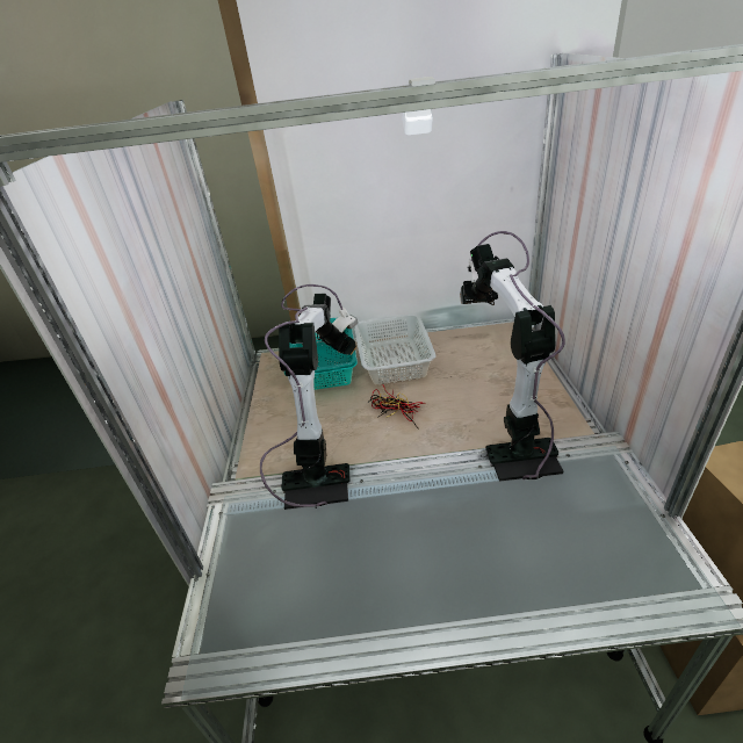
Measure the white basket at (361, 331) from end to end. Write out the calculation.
Physical size ≈ 26.9 cm
Edges: (359, 354), (431, 342)
Size in pixels = √((431 − 359)² + (354 − 342)²) = 73 px
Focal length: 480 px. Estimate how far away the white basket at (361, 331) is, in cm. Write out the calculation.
Depth = focal length × physical size ÷ size in pixels = 480 × 26.9 ÷ 73 = 176.9 cm
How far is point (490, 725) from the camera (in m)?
1.53
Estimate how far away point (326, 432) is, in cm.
159.9
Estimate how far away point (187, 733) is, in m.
1.60
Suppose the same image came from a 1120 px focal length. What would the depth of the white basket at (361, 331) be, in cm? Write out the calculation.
Depth = focal length × physical size ÷ size in pixels = 1120 × 26.9 ÷ 73 = 412.7 cm
